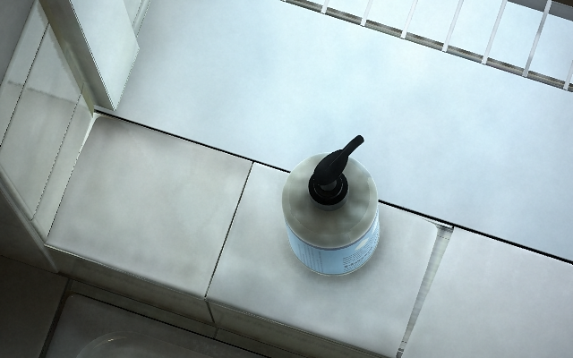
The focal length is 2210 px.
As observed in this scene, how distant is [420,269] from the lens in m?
1.620

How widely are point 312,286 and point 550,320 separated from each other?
0.174 meters

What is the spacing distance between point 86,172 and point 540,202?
0.337 metres

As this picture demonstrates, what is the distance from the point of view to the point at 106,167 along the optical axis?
165.0 centimetres

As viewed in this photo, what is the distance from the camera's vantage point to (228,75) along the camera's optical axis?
5.451 feet

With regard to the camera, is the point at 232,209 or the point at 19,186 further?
the point at 232,209

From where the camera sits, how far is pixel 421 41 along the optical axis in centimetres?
132.1

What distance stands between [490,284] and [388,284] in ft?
0.244

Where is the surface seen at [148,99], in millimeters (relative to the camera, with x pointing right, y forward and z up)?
(-104, 1659, 59)

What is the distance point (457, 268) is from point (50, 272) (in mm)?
326

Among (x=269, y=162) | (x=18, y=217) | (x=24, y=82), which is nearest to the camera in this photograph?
(x=24, y=82)

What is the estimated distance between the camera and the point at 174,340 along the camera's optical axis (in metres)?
1.703

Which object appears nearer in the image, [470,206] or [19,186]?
[19,186]

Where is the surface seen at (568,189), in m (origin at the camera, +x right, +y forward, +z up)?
(0.208, 1.628, -0.008)

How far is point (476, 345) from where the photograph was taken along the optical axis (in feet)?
5.265

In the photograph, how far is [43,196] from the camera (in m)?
1.582

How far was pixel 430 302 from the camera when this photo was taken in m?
1.614
